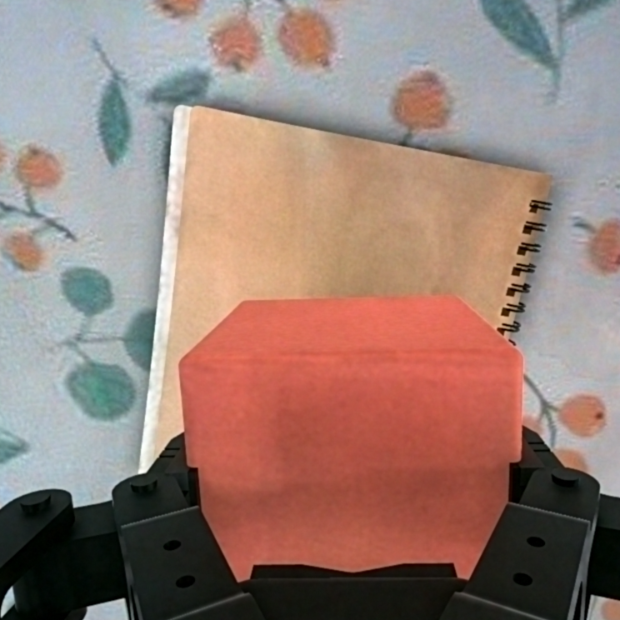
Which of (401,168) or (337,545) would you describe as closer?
(337,545)

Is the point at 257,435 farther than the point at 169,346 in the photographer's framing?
No

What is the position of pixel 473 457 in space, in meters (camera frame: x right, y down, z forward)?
(0.034, 0.031, 0.114)

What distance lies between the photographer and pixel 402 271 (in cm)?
22.8

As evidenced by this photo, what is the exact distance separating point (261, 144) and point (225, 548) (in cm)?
15.2

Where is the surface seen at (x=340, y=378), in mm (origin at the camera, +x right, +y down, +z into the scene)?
(6, 14, 113)

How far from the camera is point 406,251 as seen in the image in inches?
8.92

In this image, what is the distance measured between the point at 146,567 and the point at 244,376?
1.73 inches

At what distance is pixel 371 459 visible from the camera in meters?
0.116

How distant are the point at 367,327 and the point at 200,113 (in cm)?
12.4

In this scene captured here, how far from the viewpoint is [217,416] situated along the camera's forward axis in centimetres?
11.6

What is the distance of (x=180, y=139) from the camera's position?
219mm

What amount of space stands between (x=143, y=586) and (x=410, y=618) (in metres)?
0.035

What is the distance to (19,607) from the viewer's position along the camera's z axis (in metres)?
0.103

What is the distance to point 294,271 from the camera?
0.233 meters

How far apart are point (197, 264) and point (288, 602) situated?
171 millimetres

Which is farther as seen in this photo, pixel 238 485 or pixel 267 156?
pixel 267 156

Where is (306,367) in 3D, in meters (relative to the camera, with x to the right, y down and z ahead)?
(-0.001, 0.012, 0.113)

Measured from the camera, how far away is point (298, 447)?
116 mm

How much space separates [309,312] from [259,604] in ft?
0.291

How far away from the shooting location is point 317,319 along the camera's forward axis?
14.7cm
